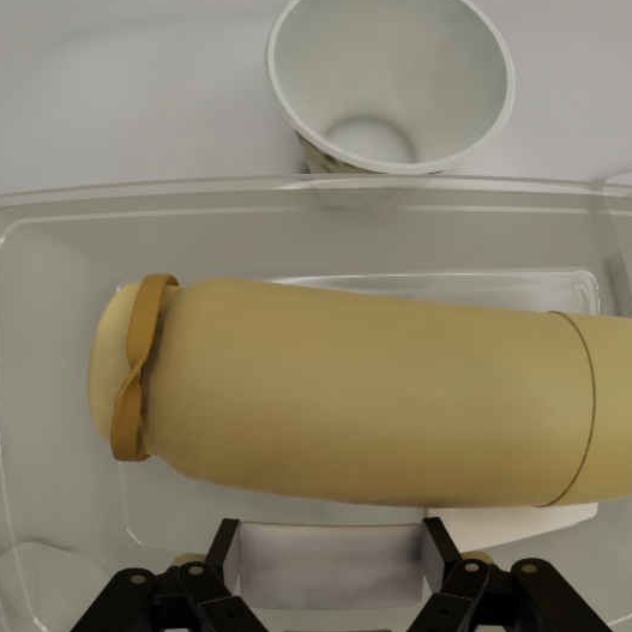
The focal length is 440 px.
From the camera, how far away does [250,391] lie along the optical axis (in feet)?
0.47

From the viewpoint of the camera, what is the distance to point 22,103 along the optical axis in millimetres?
242

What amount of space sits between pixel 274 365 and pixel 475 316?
79 millimetres

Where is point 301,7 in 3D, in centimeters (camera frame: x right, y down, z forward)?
(-0.6, -11.1, 13.1)

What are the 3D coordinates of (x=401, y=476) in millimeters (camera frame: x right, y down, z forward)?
(29, 56, 145)

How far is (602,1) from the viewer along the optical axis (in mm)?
240

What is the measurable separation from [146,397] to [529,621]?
0.15m

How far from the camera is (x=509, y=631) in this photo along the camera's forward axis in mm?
110

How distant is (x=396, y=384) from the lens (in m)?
0.14

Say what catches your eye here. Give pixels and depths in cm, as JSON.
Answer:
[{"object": "small rectangular block", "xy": [319, 578], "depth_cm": 16.2}, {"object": "paper cup", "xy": [377, 103], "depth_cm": 21.6}, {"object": "yellow cylinder", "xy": [270, 359], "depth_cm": 14.5}]

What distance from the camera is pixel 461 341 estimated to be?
151 millimetres

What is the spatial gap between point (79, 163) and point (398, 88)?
0.20 meters

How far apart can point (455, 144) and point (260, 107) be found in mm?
126

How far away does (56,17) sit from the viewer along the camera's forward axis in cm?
24.5

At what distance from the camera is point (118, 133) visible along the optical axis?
0.788 feet

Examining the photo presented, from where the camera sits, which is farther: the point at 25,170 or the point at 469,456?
the point at 25,170

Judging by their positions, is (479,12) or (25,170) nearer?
(479,12)
